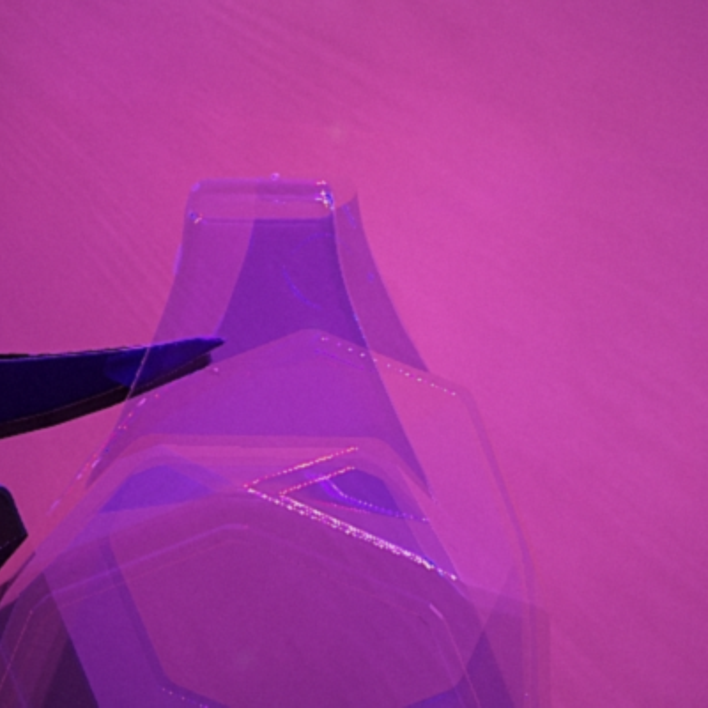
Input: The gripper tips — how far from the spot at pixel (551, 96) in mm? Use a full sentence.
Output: The gap between the jaw tips and the spot at pixel (551, 96) is about 332 mm.
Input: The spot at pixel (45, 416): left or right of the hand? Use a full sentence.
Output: Relative to the gripper, the spot at pixel (45, 416) is on the left.
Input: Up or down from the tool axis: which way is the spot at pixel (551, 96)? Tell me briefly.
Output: The gripper should go down.
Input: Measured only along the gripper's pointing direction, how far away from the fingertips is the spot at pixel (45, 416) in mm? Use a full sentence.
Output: To be level with the spot at pixel (45, 416), the gripper must still advance 65 mm.
